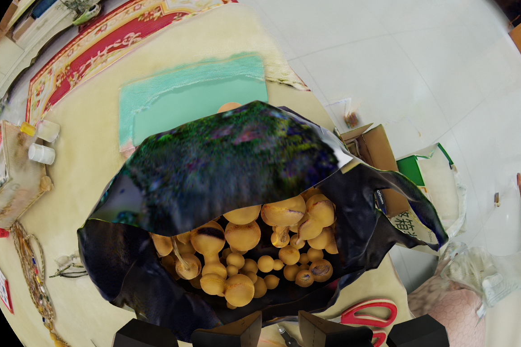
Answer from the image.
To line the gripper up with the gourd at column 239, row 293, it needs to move 3.9 centimeters left.
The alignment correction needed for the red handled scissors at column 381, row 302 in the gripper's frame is 15.2 centimeters right and 6.2 centimeters down.
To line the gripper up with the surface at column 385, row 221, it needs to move 11.2 centimeters right.
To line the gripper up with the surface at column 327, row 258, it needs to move 6.5 centimeters right.
